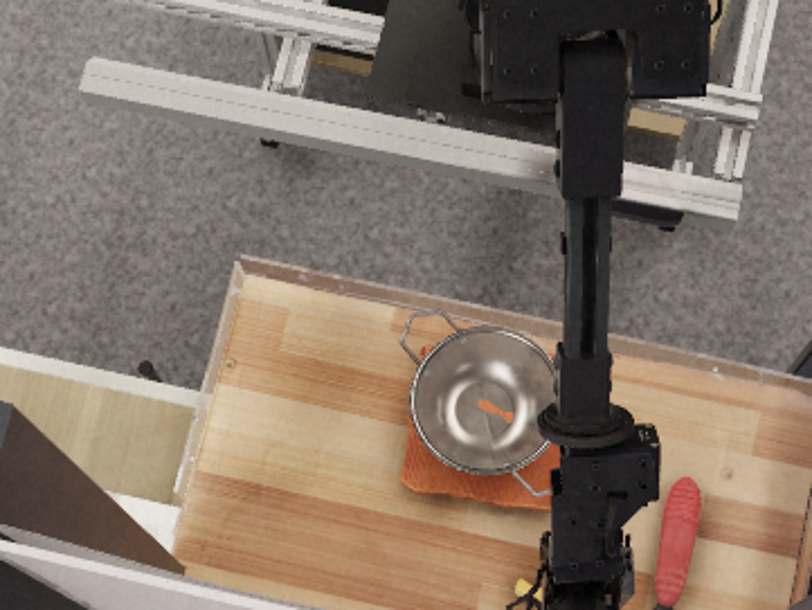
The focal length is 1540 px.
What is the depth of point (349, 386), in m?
1.018
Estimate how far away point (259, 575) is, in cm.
99.5
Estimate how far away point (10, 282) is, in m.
1.675
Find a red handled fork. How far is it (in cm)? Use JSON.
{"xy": [675, 552], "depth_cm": 97.3}
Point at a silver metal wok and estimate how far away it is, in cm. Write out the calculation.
Pixel: (471, 433)
Endpoints: (472, 474), (480, 326)
Apparent size = sqrt((480 - 472)^2 + (474 - 326)^2) = 148 px
Physical size: about 9.6 cm
Distance from the camera = focal length * physical size / apparent size = 1540 * 9.6 / 148 = 99.9 cm
